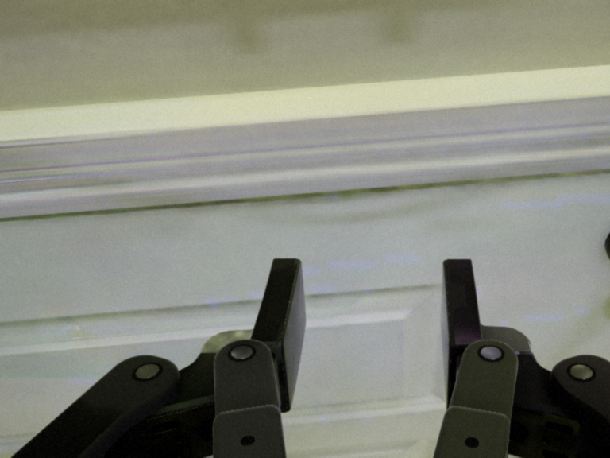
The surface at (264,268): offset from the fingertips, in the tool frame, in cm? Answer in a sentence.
Move 6.8cm left, 9.5cm down and 16.7cm forward.

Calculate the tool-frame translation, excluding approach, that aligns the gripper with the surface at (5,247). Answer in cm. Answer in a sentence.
To center the surface at (5,247) on the tool axis, the gripper moves 19.1cm left and 6.4cm down.

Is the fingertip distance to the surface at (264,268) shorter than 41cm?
yes

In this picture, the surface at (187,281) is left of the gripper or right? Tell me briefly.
Left.

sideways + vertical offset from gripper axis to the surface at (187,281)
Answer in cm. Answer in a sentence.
It's 11.4cm left and 10.4cm down in the gripper's frame.

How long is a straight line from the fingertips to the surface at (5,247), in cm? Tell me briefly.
About 24.3cm from the surface at (5,247).

